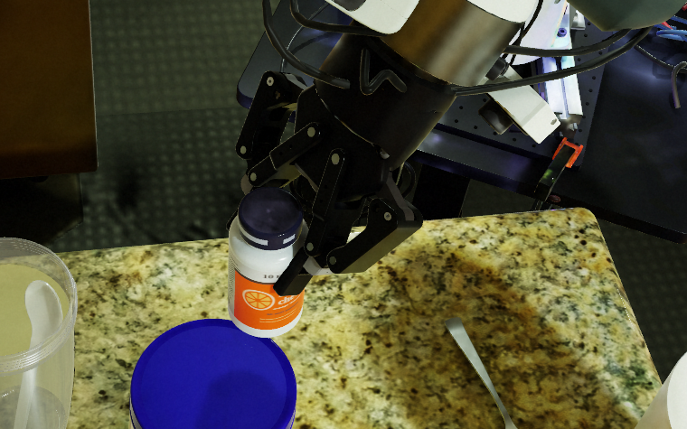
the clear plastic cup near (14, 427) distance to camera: 90.6cm
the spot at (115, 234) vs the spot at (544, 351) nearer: The spot at (544, 351)
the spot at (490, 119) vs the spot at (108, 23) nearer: The spot at (490, 119)
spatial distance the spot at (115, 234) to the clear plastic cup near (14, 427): 143.2cm
